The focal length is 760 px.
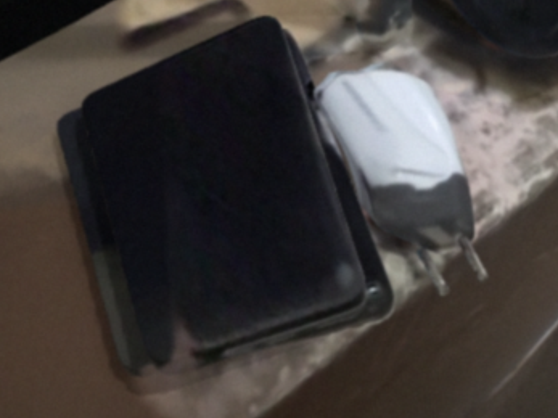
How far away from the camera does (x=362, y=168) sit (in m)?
0.323

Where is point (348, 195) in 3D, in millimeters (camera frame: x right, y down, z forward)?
(29, -6, 323)

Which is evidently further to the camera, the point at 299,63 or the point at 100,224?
the point at 299,63

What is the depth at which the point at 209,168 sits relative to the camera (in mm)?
324

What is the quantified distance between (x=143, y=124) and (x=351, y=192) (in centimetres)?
9.8

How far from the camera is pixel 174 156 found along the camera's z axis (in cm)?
33.1

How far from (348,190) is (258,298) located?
69mm

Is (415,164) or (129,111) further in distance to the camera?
(129,111)

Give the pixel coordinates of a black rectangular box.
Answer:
[203,137]

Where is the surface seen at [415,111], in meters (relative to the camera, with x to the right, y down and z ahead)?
(0.058, -0.042, 0.323)

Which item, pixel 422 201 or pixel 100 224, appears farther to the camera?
pixel 100 224

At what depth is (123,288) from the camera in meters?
0.312

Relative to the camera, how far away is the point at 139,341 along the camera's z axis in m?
0.296

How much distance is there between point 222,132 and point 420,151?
0.288 ft

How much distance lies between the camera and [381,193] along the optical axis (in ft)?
1.033

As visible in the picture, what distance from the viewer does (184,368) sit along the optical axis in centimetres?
28.1

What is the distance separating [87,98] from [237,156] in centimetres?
8.3

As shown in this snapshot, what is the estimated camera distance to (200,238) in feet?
0.995
